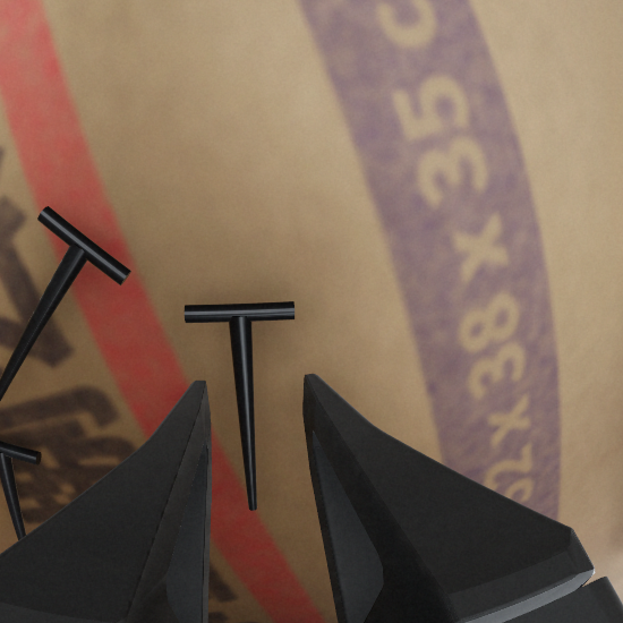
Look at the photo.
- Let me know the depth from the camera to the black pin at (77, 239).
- 9.8cm
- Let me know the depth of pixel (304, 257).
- 11.4cm
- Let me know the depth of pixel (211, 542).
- 14.5cm
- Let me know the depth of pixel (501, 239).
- 12.3cm
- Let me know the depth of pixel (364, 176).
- 11.0cm
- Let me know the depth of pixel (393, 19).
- 9.7cm
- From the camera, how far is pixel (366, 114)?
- 10.5cm
